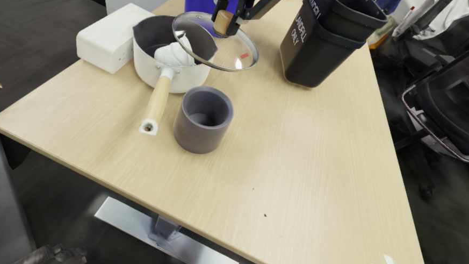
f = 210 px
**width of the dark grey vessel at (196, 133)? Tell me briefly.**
About 0.084 m.

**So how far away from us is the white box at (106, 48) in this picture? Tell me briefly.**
0.382 m or so.

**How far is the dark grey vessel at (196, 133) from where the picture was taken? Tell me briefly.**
About 0.319 m from the camera.

